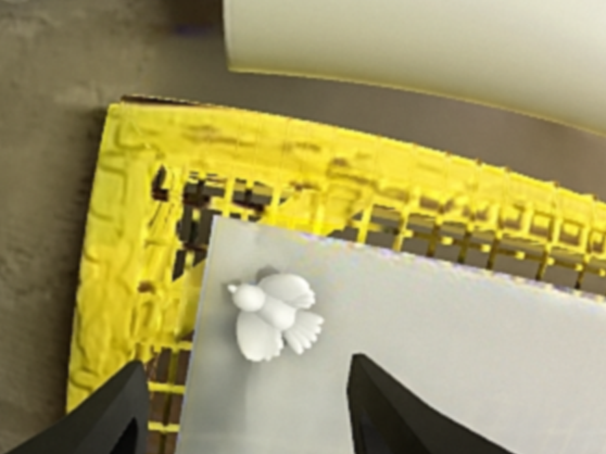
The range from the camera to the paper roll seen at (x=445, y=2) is 0.111 meters.
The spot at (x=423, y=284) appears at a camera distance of 0.148 meters.
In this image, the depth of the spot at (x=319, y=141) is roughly 0.142 meters.
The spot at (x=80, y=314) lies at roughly 0.132 meters from the camera.
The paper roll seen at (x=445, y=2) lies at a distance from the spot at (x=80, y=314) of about 0.154 meters.
